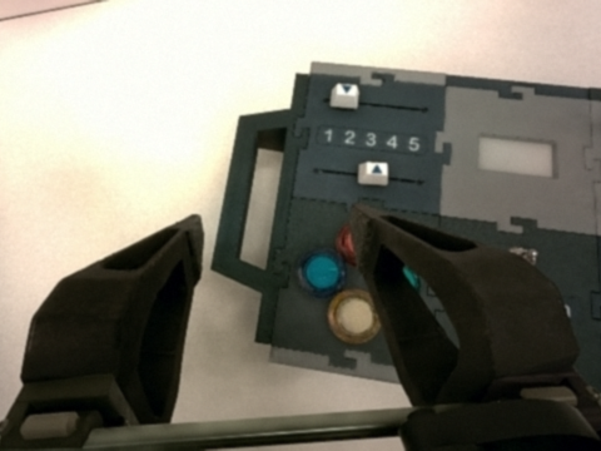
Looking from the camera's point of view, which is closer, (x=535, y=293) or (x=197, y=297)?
(x=535, y=293)

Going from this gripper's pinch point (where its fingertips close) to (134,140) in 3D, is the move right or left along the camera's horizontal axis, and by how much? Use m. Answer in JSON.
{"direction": "left", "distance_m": 0.158}

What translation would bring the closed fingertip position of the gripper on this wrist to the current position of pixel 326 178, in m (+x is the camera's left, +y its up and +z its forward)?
(-0.027, 0.036, 0.102)

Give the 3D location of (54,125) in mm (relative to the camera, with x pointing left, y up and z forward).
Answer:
(254, 103, 335)

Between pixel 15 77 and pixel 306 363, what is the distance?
414 millimetres

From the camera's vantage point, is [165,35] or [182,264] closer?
[182,264]

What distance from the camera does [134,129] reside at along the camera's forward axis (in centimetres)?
33.9

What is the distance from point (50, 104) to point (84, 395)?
15.18 inches

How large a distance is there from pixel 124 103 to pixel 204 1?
5.75 inches

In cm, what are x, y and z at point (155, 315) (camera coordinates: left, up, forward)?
(5.1, -3.1, 11.7)

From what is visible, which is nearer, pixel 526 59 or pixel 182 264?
pixel 182 264

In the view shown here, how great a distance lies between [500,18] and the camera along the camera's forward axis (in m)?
0.389

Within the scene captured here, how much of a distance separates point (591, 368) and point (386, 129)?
19.4 cm

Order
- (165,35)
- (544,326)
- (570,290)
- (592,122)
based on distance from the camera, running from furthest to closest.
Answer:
1. (165,35)
2. (592,122)
3. (570,290)
4. (544,326)

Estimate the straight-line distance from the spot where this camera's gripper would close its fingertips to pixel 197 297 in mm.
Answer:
193

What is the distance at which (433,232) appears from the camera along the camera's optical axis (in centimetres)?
11.3

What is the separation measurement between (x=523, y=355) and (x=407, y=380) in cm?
4.2

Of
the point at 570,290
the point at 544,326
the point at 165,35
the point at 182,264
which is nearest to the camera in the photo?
the point at 544,326

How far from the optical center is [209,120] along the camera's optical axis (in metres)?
0.345

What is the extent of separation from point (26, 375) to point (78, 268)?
283 millimetres

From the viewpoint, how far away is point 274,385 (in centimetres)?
29.5

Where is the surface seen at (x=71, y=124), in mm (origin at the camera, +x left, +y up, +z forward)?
(236, 104, 336)

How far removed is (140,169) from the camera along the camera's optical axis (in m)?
0.330

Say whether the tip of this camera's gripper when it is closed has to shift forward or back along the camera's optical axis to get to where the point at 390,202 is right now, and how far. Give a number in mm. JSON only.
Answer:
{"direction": "forward", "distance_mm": 101}

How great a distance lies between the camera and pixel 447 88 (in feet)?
0.875

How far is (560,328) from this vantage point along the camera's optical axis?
8.0cm

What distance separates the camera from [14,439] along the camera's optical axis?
0.060 metres
